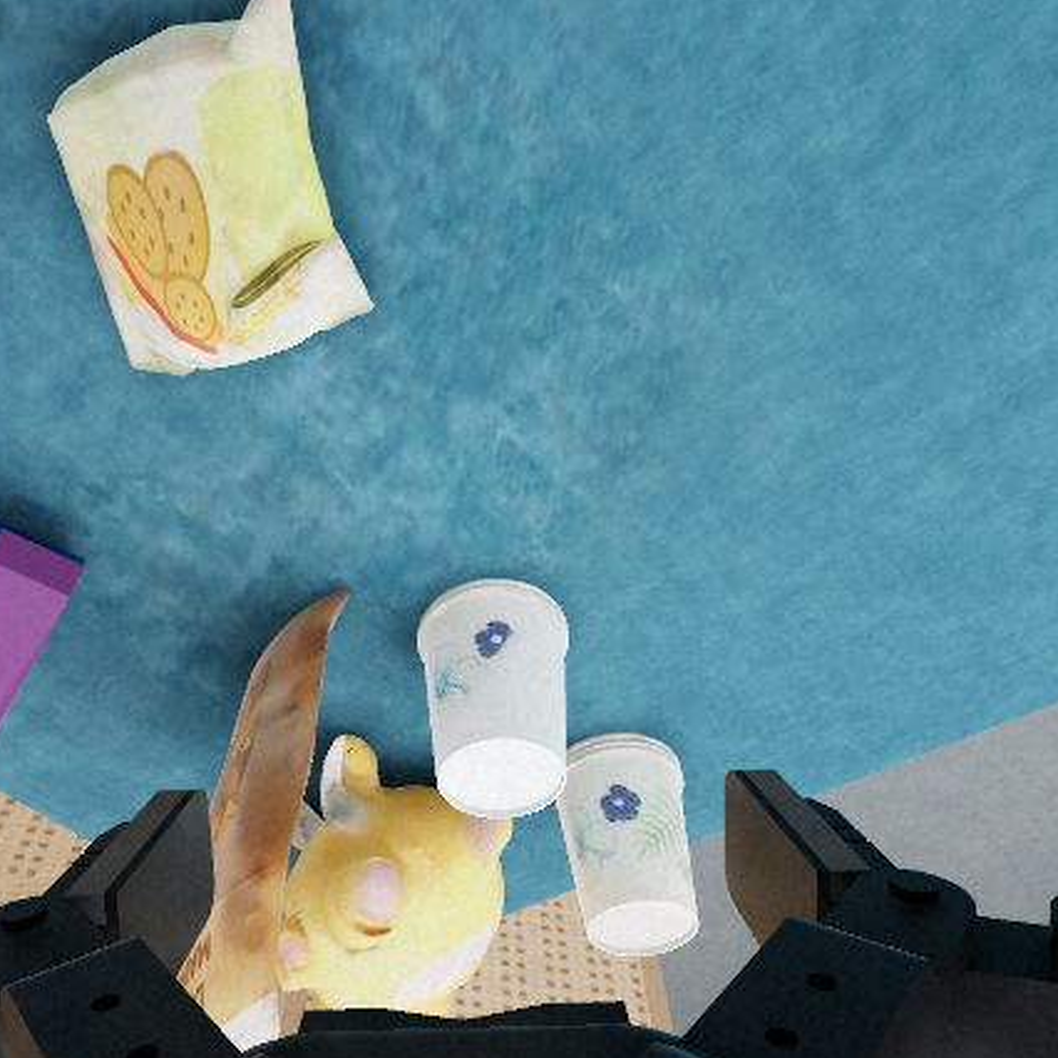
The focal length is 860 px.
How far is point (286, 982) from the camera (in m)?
0.41
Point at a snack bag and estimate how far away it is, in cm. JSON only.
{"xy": [187, 137], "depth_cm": 25.8}
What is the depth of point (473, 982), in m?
1.10
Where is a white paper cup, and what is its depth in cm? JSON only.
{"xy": [483, 664], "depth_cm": 37.5}
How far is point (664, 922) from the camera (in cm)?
43.6
